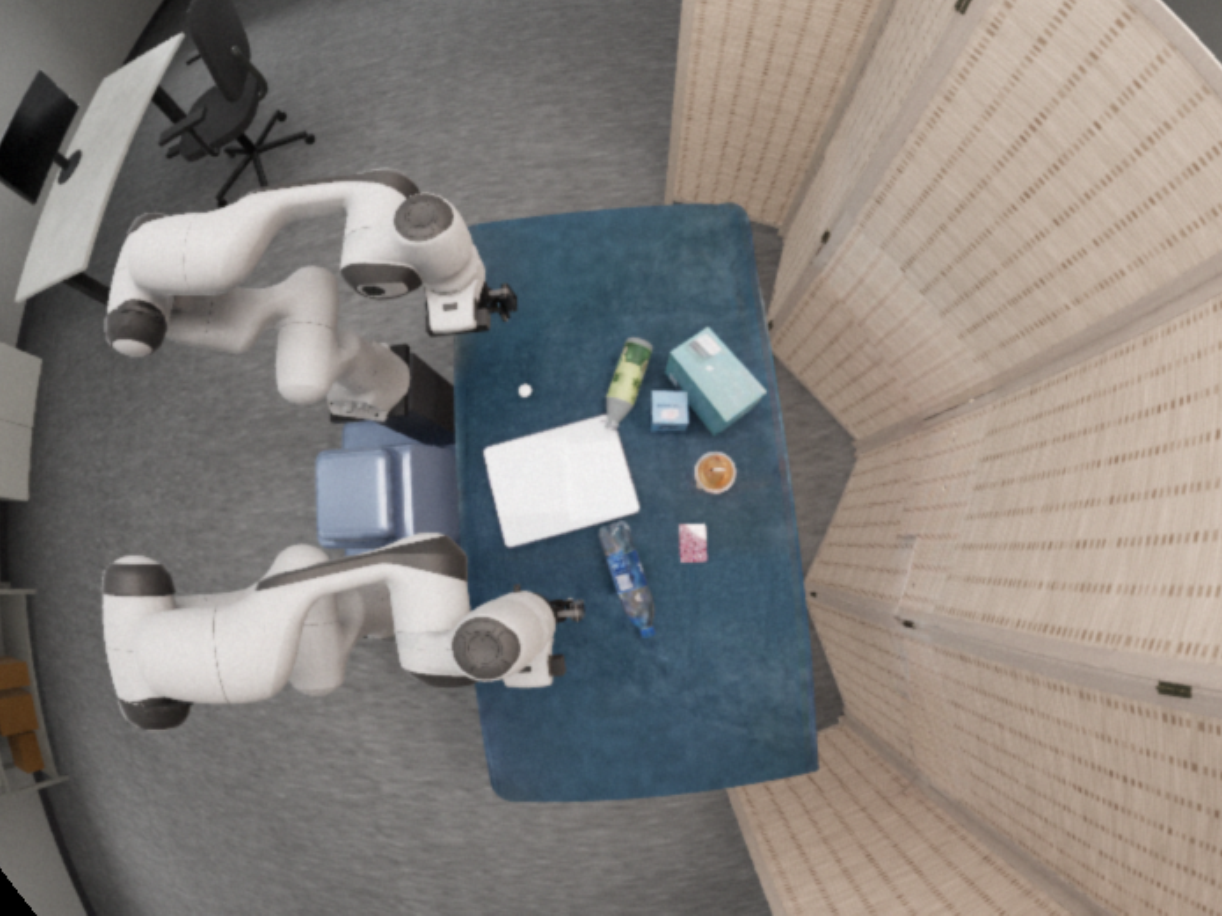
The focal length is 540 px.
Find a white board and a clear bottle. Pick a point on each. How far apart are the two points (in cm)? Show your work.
White board: at (540, 479), depth ≈ 113.6 cm
Clear bottle: at (623, 568), depth ≈ 104.2 cm
Gap in the image plane ≈ 24.4 cm
Depth gap = 113.6 - 104.2 = 9.4 cm
Total distance = √(gap in the image plane² + depth gap²) = √(24.4² + 9.4²) = 26.1 cm
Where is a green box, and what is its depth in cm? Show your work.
Location: (718, 373)
Opposite edges: (683, 343), (741, 415)
Size in the image = √((741 - 683)² + (415 - 343)²) = 92 px
Actual size ≈ 17.8 cm
Distance from the camera = focal length · actual size / size in the image = 540 · 17.8 / 92 = 104.5 cm
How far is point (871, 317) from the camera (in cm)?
130.0
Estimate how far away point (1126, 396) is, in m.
0.609
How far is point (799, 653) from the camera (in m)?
1.066
